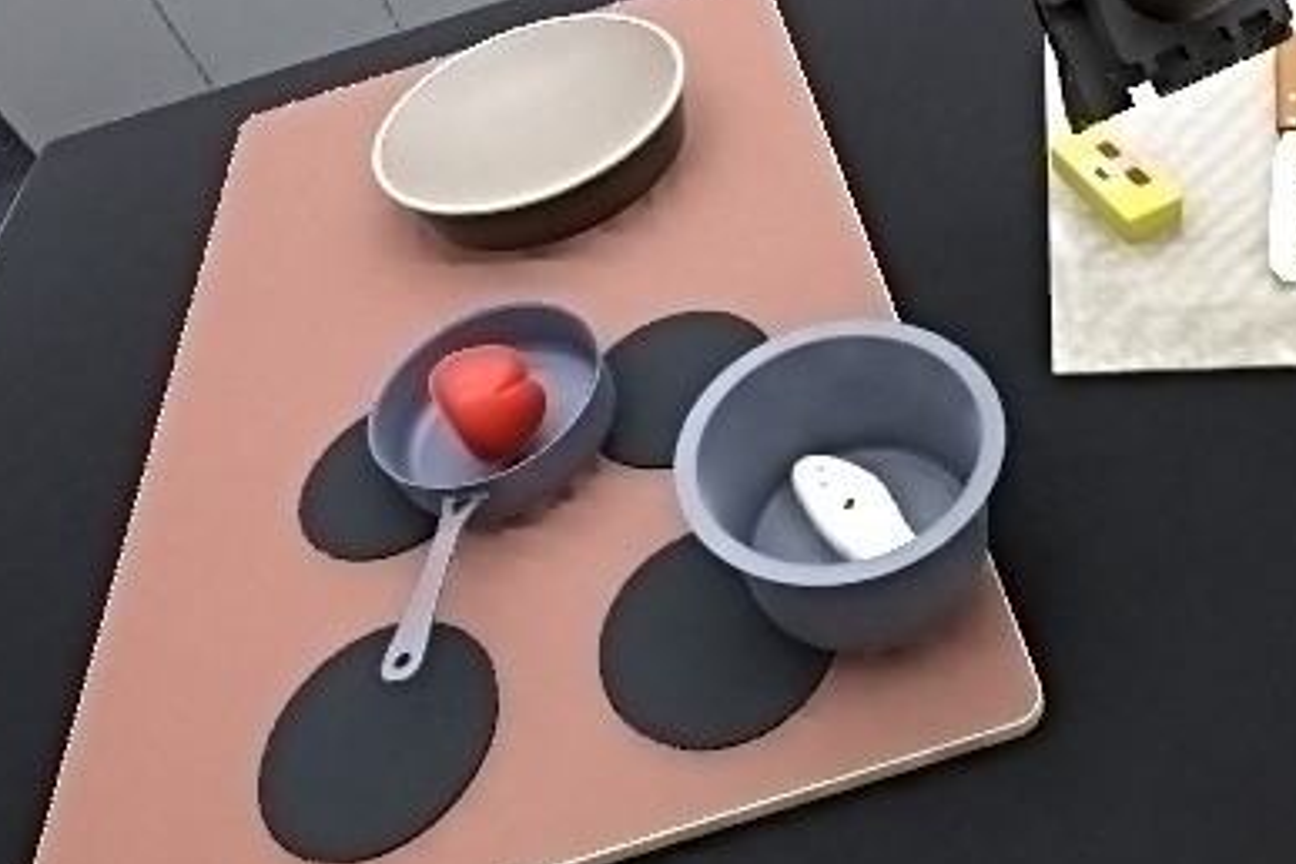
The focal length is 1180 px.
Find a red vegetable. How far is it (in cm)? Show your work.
Location: (463, 386)
Endpoints: (460, 352), (524, 448)
Span in pixels = sqrt((524 - 460)^2 + (448 - 352)^2) = 115 px
Physical span ≈ 5.5 cm
Distance from the camera = focal length * physical span / span in pixels = 1180 * 5.5 / 115 = 56.4 cm
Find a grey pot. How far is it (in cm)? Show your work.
Location: (942, 410)
Endpoints: (747, 351), (969, 595)
Span in pixels = sqrt((969 - 747)^2 + (595 - 351)^2) = 330 px
Physical span ≈ 13.4 cm
Distance from the camera = focal length * physical span / span in pixels = 1180 * 13.4 / 330 = 47.9 cm
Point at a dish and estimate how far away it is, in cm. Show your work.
Location: (483, 169)
Endpoints: (391, 194), (682, 77)
Span in pixels = sqrt((682 - 391)^2 + (194 - 77)^2) = 314 px
Physical span ≈ 19.0 cm
Distance from the camera = focal length * physical span / span in pixels = 1180 * 19.0 / 314 = 71.4 cm
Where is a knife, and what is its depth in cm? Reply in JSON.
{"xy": [1287, 92], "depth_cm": 65.7}
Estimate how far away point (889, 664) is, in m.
0.467
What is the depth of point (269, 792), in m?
0.484
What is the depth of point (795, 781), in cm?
44.2
